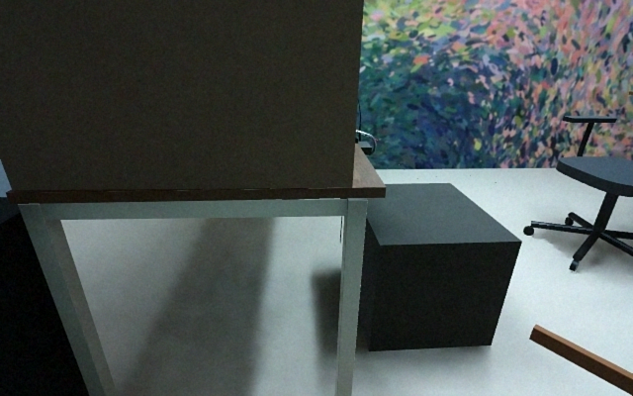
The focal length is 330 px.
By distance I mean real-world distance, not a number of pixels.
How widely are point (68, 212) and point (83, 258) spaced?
50.06 inches

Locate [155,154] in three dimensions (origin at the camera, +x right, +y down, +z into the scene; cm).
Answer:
(-32.8, -8.8, 68.0)

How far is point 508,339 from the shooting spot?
1.292 m

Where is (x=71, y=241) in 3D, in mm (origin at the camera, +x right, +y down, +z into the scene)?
(-1401, 246, 1908)

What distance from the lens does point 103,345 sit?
123.9 cm

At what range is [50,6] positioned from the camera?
569 mm

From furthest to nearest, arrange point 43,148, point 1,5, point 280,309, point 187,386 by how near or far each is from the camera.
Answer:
point 280,309 > point 187,386 > point 43,148 > point 1,5

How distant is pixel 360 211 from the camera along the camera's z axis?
745mm

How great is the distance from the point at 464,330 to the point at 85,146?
128.7 centimetres

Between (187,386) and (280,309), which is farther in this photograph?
(280,309)

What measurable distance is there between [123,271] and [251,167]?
1.325 m

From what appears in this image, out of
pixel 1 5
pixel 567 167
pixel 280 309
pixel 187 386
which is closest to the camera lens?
pixel 1 5

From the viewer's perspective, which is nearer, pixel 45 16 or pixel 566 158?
pixel 45 16

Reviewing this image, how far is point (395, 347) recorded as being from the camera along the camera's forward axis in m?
1.230

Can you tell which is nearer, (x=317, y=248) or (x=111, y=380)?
(x=111, y=380)

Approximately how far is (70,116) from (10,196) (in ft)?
0.731

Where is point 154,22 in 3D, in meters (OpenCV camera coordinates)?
(-0.284, -0.309, 0.586)

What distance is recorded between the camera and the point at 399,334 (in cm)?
120.4

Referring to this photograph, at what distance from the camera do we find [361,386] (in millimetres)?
1098

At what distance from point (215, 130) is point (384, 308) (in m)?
0.832

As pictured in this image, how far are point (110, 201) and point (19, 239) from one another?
0.232 m

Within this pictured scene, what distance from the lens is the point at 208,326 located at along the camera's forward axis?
52.39 inches

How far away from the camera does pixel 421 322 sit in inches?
46.82
